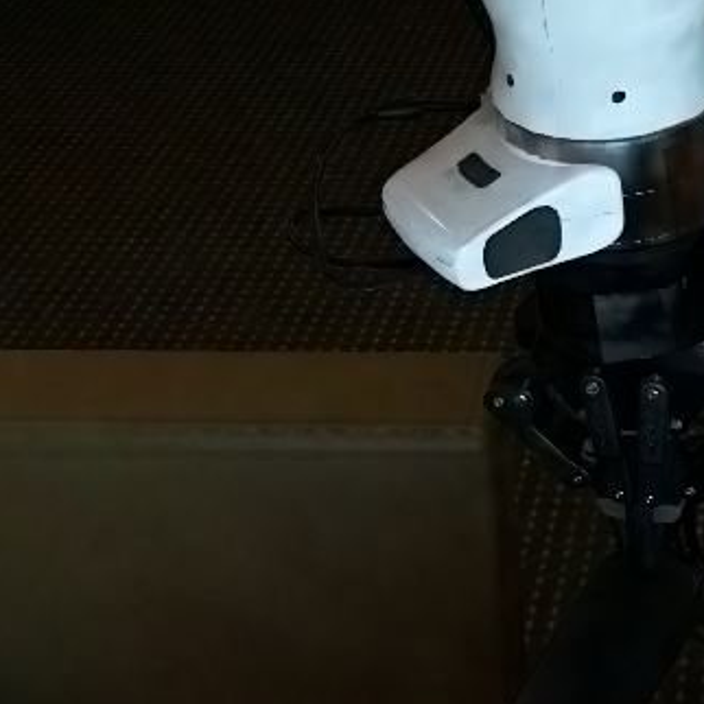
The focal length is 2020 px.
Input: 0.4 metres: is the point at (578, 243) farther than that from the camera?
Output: Yep.
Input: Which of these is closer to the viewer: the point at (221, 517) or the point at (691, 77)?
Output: The point at (691, 77).
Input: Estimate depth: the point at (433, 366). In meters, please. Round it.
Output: 1.2 metres.
